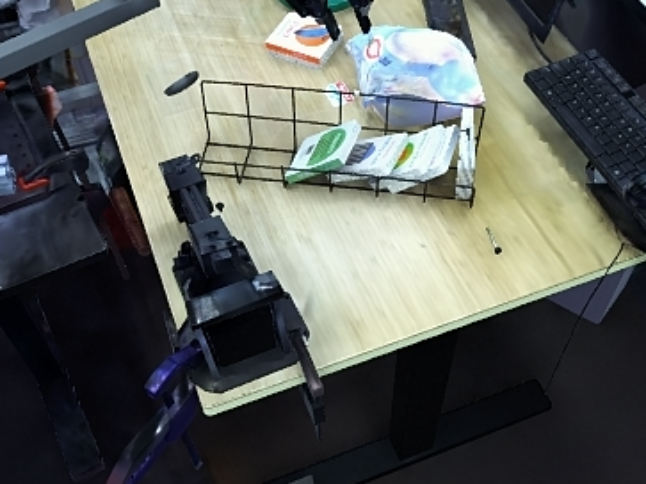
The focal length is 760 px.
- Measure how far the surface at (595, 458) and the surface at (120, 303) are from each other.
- 1.177m.
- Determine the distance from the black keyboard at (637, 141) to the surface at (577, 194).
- 0.107m.
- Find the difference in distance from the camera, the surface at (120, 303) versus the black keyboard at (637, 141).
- 0.858m.
